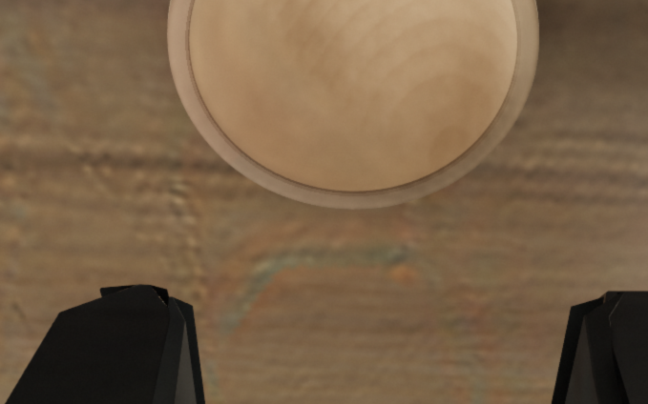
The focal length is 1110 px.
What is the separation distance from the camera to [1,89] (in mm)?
208

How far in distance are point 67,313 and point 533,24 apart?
7.1cm

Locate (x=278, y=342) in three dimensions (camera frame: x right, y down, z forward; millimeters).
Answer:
(-10, 30, 236)

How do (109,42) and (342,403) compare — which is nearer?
(109,42)

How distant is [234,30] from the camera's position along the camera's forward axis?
0.159 metres

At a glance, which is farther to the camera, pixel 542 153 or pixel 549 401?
pixel 549 401

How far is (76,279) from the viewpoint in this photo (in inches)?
9.00

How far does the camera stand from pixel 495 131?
0.146m

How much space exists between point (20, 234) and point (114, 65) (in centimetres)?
4.3

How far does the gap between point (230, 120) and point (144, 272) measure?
8.4cm

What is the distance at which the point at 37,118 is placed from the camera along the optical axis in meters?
0.211

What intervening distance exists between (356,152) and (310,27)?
0.91 inches

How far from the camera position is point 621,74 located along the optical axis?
20.4 centimetres

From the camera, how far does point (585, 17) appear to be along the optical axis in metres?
0.199

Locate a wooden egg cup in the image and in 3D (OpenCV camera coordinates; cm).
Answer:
[344, 27], at (0.3, -2.7, 17.1)

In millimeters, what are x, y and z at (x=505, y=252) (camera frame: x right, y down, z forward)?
(37, 10, 223)

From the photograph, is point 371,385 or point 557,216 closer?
point 557,216

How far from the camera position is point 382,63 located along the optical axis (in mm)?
169
